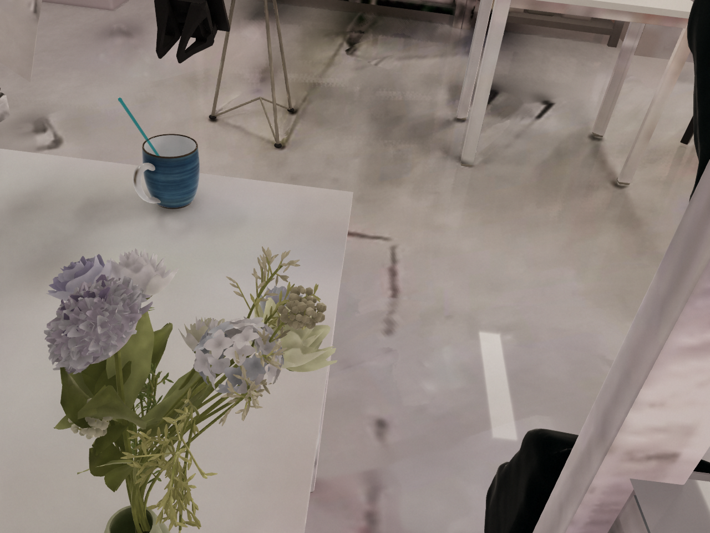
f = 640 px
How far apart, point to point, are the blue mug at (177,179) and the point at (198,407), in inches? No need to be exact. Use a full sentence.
The real-world distance between the blue mug at (177,179) and the point at (198,407) is approximately 25 in.
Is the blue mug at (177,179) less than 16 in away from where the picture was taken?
no
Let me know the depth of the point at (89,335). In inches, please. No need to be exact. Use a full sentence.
The camera sees the point at (89,335) at a depth of 13 in.
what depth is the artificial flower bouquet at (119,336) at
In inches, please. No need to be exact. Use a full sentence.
The estimated depth of the artificial flower bouquet at (119,336) from the camera is 13 in.
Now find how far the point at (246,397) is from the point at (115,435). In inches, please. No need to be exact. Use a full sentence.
The distance from the point at (115,435) to the point at (246,397) is 5 in.
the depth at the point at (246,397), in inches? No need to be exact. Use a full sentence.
The distance between the lens and the point at (246,397) is 12 in.
